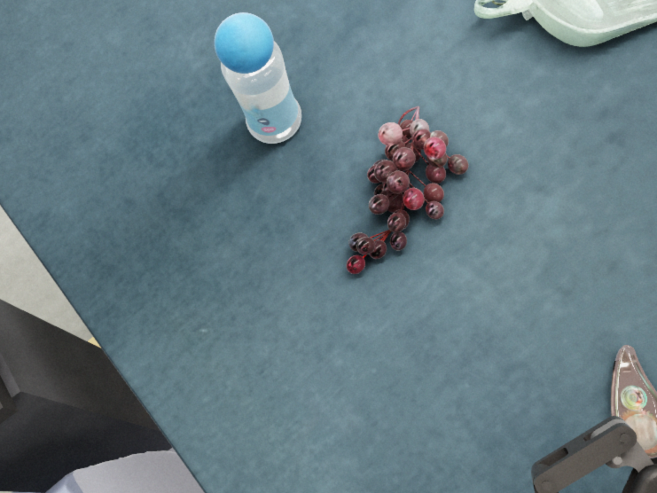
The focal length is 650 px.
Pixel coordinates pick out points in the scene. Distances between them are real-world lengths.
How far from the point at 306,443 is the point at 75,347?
421 millimetres

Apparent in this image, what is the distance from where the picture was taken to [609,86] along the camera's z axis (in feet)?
2.085

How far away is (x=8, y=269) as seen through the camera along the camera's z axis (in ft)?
5.035

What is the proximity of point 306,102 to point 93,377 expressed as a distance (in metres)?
0.440

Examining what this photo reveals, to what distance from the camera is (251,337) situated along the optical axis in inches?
23.37

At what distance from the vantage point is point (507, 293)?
0.574m

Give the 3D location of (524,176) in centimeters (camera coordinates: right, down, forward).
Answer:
(18.4, -6.5, 61.3)

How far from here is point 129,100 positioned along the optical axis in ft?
2.344

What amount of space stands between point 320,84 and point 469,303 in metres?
0.280

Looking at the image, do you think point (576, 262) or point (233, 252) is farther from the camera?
point (233, 252)

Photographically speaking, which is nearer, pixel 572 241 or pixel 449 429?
pixel 449 429

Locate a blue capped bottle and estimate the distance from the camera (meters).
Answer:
(277,101), 0.607 meters

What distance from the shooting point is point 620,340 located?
0.546m

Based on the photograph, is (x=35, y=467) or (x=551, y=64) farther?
(x=35, y=467)

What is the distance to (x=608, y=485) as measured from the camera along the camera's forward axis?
0.507 metres

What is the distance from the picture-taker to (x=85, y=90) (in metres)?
0.728

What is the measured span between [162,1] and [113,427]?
1.699 ft

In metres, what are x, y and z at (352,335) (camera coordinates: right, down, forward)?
(0.021, 0.079, 0.581)
